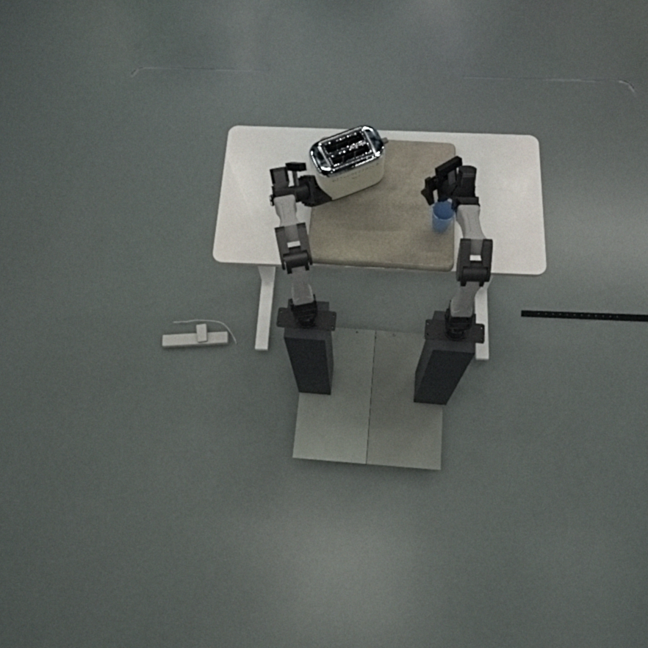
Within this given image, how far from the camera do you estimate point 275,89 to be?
11.769ft

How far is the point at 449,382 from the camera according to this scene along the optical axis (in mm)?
2546

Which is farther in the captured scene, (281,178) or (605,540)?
(605,540)

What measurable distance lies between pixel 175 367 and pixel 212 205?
0.85 meters

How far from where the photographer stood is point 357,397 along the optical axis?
2.90 m

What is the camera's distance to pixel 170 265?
323.8 centimetres

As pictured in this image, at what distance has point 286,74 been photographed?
3619 millimetres

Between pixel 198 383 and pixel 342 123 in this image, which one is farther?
pixel 342 123

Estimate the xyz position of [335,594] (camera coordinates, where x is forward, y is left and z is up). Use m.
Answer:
(2.689, -0.046, -1.089)

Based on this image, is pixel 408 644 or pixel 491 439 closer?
pixel 408 644

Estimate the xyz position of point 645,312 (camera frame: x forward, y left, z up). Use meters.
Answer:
(3.065, -1.489, 0.053)

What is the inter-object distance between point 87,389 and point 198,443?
0.58 m

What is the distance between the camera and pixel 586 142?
340.1 centimetres

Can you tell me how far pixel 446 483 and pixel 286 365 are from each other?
87.4cm

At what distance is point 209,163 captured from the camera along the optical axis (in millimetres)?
3436

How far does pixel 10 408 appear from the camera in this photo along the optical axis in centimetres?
301.5

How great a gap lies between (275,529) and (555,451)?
124.0 centimetres
